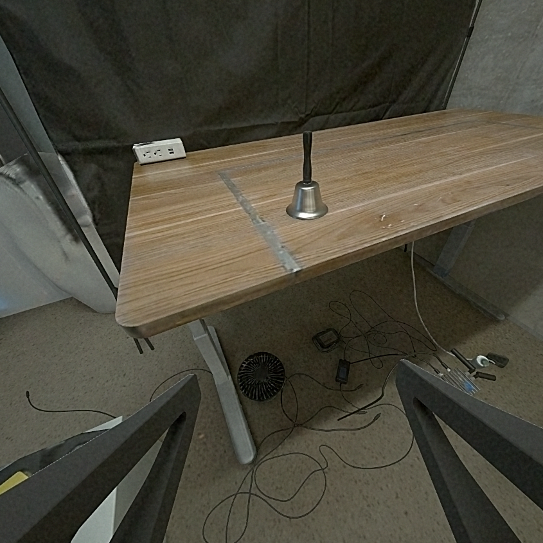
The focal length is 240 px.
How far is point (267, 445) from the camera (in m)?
0.899
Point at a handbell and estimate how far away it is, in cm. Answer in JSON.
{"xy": [310, 202], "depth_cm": 40.1}
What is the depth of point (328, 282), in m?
1.548
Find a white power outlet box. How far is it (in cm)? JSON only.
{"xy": [167, 150], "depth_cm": 71.8}
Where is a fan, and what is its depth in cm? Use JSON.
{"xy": [252, 376], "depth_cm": 100.7}
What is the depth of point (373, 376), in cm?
107.2
